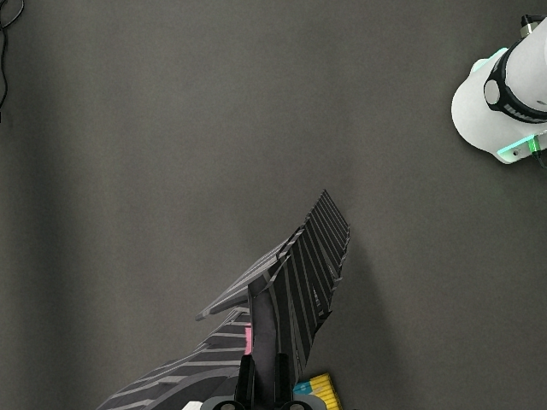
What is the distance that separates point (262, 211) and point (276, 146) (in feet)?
0.396

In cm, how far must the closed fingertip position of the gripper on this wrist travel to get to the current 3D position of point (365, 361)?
52.5

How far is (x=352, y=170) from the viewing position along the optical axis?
26.82 inches

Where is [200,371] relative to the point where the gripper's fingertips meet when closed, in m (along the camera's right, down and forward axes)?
(-0.061, 0.069, 0.162)

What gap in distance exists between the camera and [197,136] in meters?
0.703

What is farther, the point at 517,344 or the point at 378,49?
the point at 378,49

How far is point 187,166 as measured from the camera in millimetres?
697

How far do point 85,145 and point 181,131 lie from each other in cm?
18.1

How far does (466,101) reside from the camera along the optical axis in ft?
2.053

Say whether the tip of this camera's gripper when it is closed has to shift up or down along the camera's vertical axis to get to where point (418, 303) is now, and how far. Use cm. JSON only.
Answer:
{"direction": "down", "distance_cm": 9.0}

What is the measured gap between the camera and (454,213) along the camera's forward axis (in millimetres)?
663

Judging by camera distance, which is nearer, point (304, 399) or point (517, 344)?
point (304, 399)

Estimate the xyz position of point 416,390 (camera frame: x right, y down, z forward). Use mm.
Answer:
(237, 307, 632)

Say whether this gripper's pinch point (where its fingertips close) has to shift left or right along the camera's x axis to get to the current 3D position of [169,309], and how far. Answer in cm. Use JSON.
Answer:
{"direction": "left", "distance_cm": 17.8}

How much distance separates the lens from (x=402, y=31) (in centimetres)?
70.8

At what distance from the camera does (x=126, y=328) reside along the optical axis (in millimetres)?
668

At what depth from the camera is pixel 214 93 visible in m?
0.711

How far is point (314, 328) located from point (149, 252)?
46.0 centimetres

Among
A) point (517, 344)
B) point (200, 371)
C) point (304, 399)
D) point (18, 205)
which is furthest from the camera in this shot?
point (18, 205)

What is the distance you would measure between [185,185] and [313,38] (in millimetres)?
363

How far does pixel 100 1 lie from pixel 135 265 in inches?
20.34

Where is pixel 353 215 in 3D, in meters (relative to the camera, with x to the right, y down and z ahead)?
(0.140, 0.019, 0.672)

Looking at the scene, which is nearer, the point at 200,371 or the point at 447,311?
the point at 200,371

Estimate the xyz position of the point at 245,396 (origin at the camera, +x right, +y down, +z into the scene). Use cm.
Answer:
(-1.0, 7.2, 14.4)

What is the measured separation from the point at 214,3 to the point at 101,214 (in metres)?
0.452

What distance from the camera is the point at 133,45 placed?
730 mm

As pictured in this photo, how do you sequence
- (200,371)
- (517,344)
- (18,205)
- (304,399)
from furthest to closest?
(18,205), (517,344), (200,371), (304,399)
